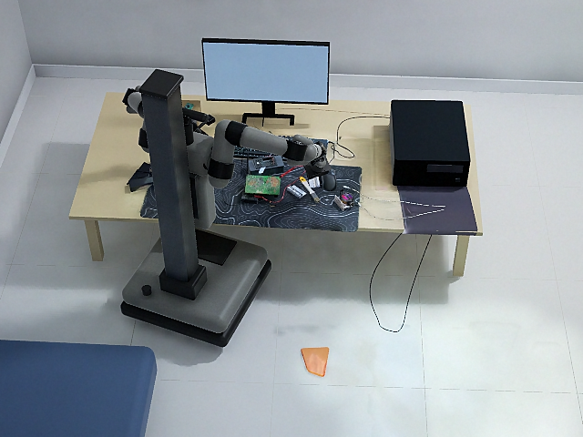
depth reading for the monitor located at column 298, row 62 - 4.5 m.
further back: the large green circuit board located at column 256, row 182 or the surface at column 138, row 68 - The surface at column 138, row 68.
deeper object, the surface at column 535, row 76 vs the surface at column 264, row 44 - The surface at column 535, row 76.
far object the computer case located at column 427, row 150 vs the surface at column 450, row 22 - The surface at column 450, row 22.
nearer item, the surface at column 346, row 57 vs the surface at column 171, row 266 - The surface at column 171, row 266.
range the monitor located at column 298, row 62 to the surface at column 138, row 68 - 1.3 m.
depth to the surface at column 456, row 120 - 4.5 m.
